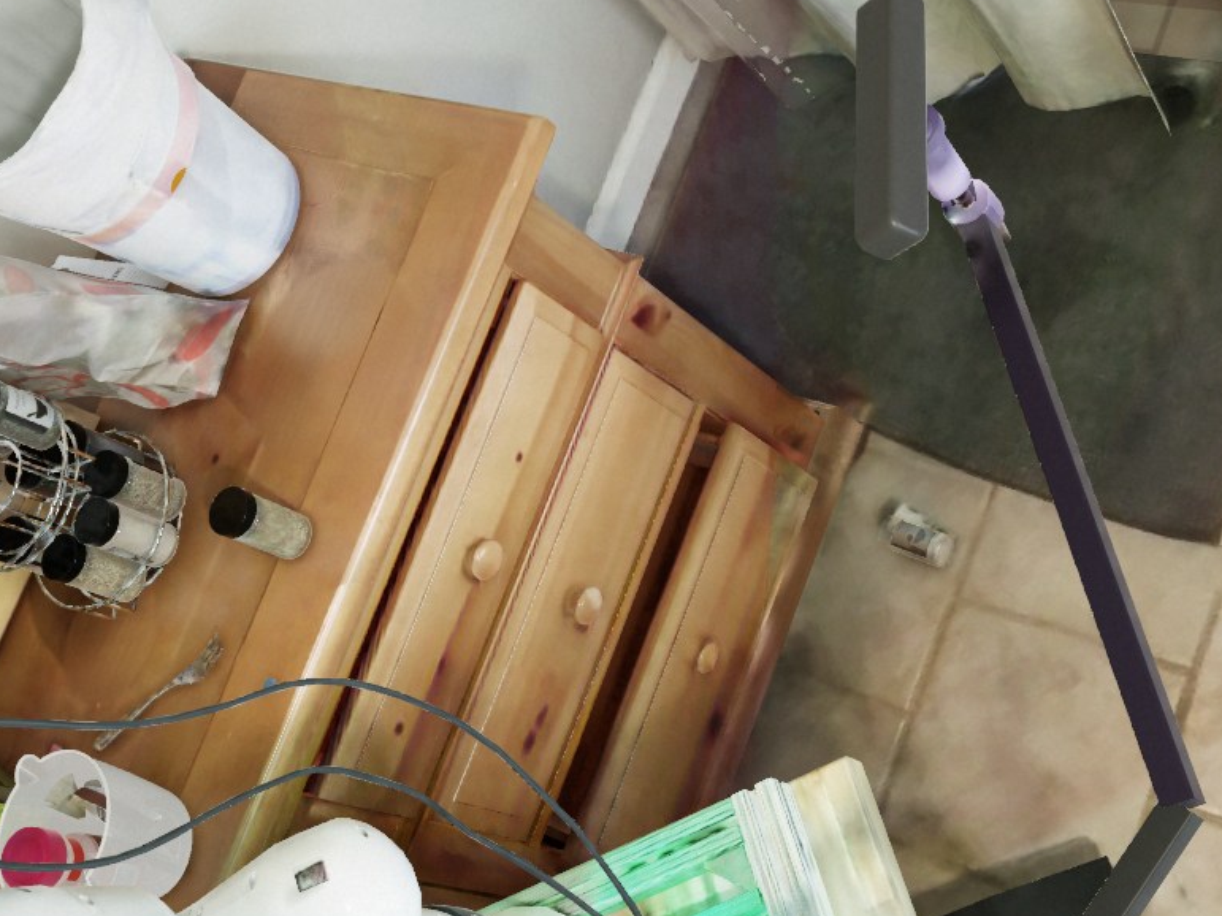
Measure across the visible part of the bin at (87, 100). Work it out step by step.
Actual span ~ 21.4 cm
Edges: (62, 235), (150, 14)
Apparent span = sqrt((150 - 62)**2 + (235 - 14)**2) = 238 px
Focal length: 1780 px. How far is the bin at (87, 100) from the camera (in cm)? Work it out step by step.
Distance from the camera = focal length * actual span / apparent span = 1780 * 21.4 / 238 = 160.1 cm
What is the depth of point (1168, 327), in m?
2.216
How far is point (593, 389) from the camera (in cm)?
189.4
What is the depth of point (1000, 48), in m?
2.169
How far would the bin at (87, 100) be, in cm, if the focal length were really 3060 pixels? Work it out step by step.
Distance from the camera = focal length * actual span / apparent span = 3060 * 21.4 / 238 = 275.1 cm
